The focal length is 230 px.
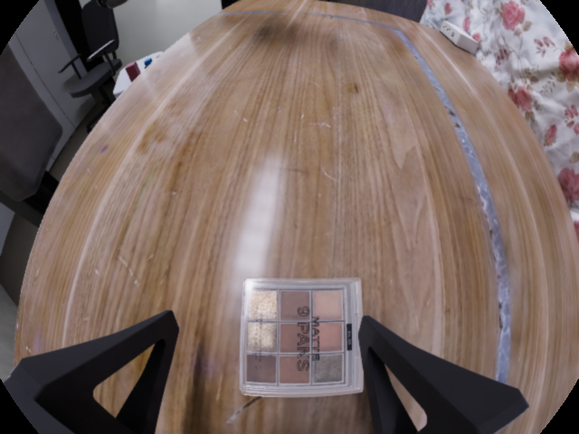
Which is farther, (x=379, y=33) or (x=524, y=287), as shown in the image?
(x=379, y=33)

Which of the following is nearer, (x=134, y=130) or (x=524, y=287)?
(x=524, y=287)

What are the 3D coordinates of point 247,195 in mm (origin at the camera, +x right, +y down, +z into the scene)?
(-30, -15, 162)

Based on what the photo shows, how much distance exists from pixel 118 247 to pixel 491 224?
323 millimetres

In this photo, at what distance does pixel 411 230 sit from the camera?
0.15 m

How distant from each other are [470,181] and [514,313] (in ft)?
0.44

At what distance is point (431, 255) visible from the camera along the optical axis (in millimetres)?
143

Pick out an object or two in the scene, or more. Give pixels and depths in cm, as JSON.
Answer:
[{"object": "eyeshadow palette", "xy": [319, 351], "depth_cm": 10.6}, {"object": "white box", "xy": [463, 42], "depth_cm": 36.9}]

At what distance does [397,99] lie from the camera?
0.731 feet

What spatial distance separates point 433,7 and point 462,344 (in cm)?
96.4

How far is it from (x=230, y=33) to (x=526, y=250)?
0.55 metres

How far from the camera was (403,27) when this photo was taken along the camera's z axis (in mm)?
396

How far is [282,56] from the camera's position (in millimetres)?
261

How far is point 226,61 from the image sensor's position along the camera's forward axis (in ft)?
0.85

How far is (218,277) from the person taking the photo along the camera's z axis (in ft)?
0.45

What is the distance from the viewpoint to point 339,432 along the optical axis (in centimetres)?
9.3

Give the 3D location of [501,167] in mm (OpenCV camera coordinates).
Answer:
(257, -60, 187)
